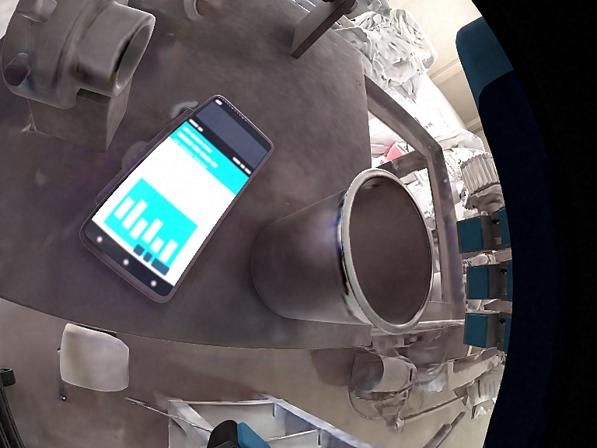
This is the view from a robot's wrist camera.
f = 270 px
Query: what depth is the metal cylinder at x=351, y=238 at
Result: around 25.9 cm
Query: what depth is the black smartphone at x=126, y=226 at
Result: around 14.7 cm
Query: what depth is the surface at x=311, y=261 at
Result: around 16.4 cm
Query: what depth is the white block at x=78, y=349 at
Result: around 45.3 cm
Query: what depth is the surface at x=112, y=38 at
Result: around 8.3 cm
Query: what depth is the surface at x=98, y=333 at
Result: around 53.9 cm
